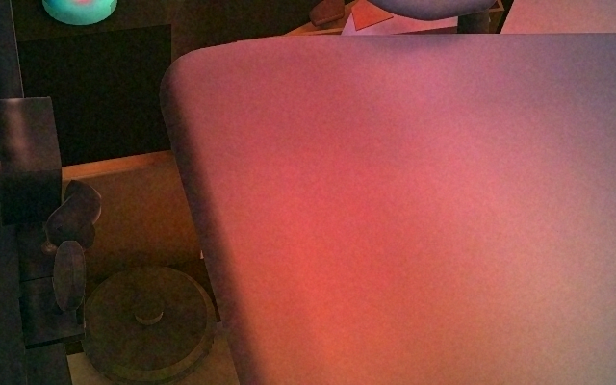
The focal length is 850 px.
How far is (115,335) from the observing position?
0.856 meters

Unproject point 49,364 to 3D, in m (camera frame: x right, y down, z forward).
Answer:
(-0.108, 0.072, 0.356)

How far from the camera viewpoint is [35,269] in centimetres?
38.0

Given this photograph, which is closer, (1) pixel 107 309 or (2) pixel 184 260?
(1) pixel 107 309

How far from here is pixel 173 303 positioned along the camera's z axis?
2.895 ft

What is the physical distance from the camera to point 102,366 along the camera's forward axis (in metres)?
0.852

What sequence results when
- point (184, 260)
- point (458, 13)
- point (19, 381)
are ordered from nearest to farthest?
point (19, 381) < point (458, 13) < point (184, 260)

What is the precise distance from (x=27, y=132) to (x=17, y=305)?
75 mm

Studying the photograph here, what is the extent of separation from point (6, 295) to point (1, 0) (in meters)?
0.190

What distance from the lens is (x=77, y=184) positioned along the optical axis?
0.387m

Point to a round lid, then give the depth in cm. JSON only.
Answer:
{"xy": [131, 330], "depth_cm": 85.8}

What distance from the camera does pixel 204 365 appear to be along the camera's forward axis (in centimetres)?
87.7

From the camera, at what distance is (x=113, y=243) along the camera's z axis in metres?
0.880

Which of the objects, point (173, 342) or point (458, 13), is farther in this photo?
point (173, 342)

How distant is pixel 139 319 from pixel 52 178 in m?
0.517

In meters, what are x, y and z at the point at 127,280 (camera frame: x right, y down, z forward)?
(-0.189, 0.092, 0.896)

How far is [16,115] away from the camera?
0.365 meters
